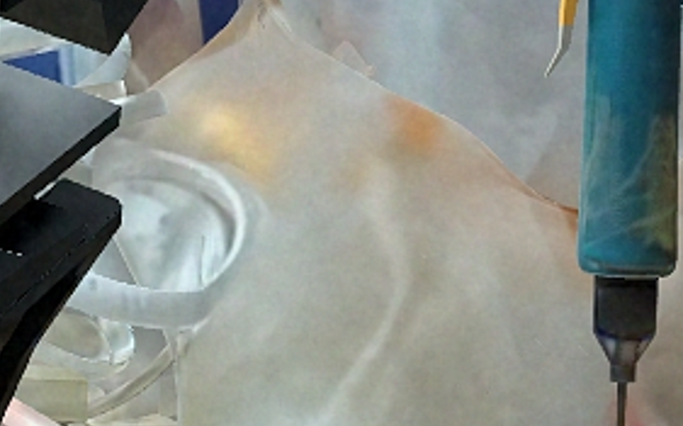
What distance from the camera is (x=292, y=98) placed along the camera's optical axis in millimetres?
1027

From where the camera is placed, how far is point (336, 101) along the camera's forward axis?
1.01 meters

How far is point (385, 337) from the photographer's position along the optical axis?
895mm

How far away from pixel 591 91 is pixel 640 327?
86 millimetres

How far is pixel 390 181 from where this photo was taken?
953mm

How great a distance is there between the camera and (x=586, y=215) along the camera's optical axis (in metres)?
0.63

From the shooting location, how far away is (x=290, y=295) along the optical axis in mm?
938

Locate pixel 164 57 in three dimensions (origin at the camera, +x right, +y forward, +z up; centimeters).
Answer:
(-12.8, 123.8, 11.2)

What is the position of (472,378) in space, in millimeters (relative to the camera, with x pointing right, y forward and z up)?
(67, 899, -85)

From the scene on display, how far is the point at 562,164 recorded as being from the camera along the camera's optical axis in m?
1.30

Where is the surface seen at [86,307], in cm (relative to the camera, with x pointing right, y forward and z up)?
(-13.4, 90.2, -5.0)

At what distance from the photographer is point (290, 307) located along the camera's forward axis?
3.062 ft

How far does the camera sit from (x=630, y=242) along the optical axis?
619mm
